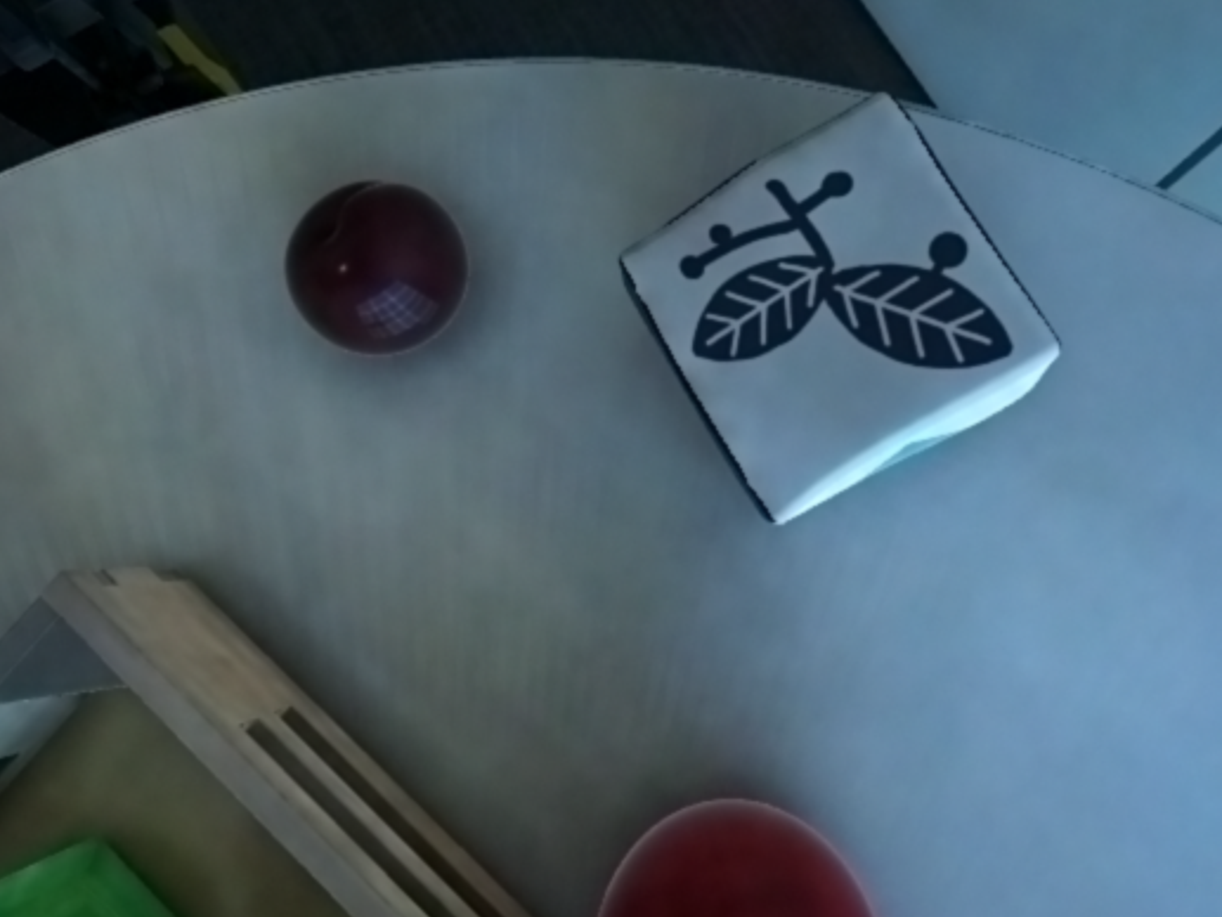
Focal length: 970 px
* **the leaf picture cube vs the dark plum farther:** the dark plum
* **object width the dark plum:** 5.1 cm
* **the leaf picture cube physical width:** 7.8 cm
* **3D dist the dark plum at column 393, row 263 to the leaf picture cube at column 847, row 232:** 12.6 cm
